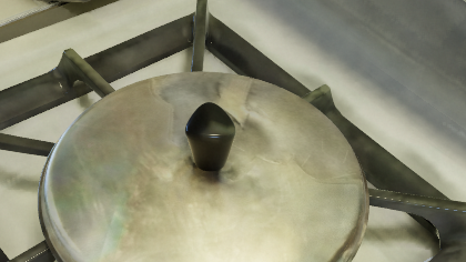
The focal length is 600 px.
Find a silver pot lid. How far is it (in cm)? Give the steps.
Pixel: (285, 202)
Opposite edges: (37, 200), (369, 200)
Span in the image = 369 - 37 = 332 px
Actual span ≈ 15.4 cm
Distance = focal length * actual span / span in the image = 600 * 15.4 / 332 = 27.8 cm
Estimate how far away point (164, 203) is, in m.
0.268
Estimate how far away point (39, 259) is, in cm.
27.0
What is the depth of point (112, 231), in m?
0.260
